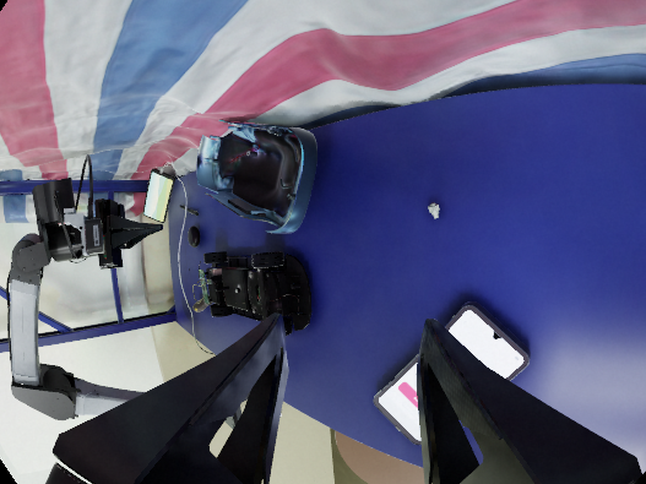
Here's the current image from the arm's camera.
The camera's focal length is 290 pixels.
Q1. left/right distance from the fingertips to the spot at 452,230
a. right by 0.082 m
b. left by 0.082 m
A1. a.

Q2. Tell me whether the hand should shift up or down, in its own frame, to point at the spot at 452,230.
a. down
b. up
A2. a.

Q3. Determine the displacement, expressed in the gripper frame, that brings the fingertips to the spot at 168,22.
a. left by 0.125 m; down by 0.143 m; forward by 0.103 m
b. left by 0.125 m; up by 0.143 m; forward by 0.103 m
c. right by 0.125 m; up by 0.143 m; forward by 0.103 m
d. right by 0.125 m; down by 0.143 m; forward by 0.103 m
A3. b.

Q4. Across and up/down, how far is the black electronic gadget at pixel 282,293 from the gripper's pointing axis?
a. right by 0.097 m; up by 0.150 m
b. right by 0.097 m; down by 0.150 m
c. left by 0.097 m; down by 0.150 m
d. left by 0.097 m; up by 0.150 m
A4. c.

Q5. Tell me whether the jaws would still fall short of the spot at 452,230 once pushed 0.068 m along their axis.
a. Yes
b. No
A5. a.

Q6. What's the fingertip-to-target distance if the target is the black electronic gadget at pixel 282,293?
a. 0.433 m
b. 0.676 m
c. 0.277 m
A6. c.

